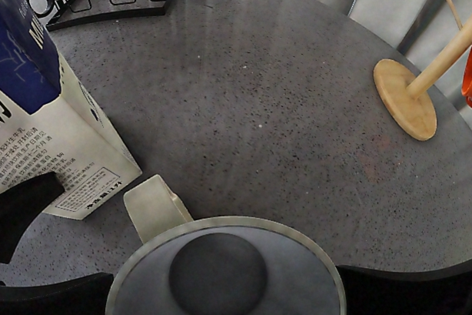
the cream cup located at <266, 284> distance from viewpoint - 127 mm
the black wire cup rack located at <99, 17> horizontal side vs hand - Left
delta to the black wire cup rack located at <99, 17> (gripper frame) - 169 mm to the left, 280 mm up, 129 mm forward
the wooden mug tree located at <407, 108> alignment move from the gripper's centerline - 243 mm to the right, 129 mm up
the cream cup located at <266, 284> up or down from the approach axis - Down
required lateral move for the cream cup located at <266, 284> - Right
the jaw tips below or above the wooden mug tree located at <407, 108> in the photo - Below
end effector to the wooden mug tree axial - 89 mm
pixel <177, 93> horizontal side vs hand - Left
